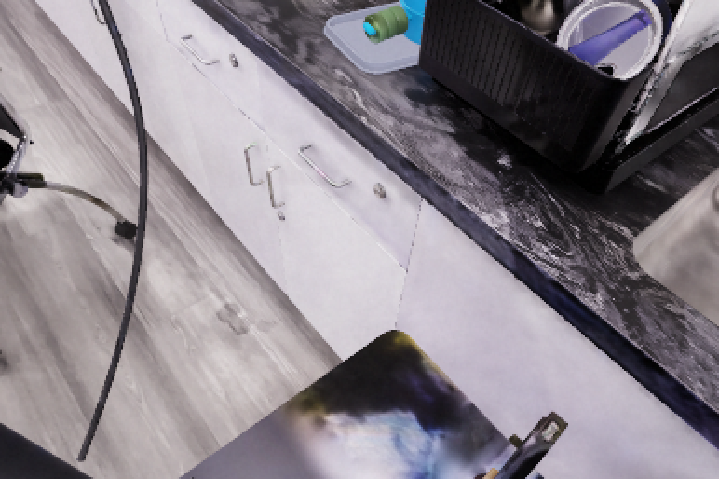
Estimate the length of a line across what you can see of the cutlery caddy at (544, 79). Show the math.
Actual span ≈ 25.6 cm
Endpoints: (424, 12), (620, 122)
Apparent span = √((620 - 424)² + (122 - 12)²) = 225 px
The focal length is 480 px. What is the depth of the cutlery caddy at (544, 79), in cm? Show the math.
Distance = focal length × actual span / apparent span = 480 × 25.6 / 225 = 54.6 cm
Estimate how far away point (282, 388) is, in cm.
132.6
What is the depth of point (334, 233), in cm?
89.6
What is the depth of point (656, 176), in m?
0.604
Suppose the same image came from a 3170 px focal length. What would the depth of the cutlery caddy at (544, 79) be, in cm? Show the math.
Distance = focal length × actual span / apparent span = 3170 × 25.6 / 225 = 360.7 cm
